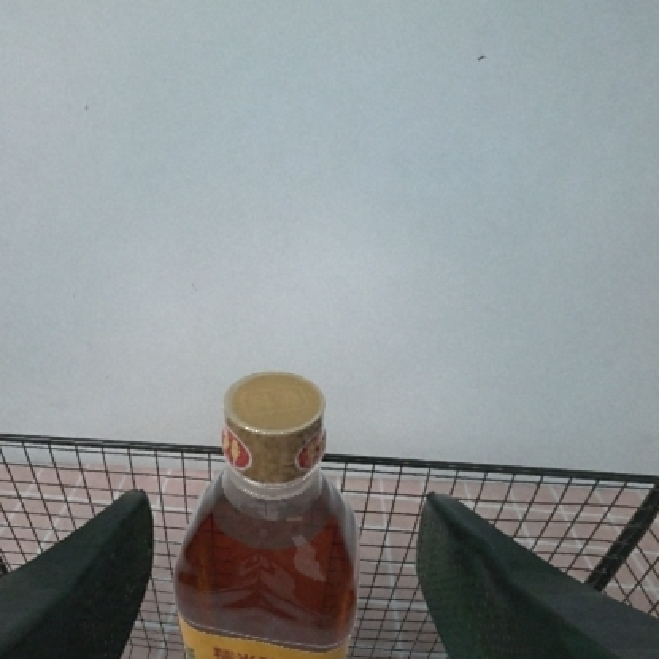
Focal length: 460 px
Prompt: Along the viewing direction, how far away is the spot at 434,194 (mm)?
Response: approx. 369 mm

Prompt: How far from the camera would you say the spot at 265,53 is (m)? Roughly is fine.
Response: approx. 0.32 m

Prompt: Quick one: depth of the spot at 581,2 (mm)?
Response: approx. 320 mm

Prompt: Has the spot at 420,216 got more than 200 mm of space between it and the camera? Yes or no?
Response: yes

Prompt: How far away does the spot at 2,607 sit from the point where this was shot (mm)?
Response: approx. 56 mm

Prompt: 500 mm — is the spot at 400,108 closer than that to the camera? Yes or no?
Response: yes

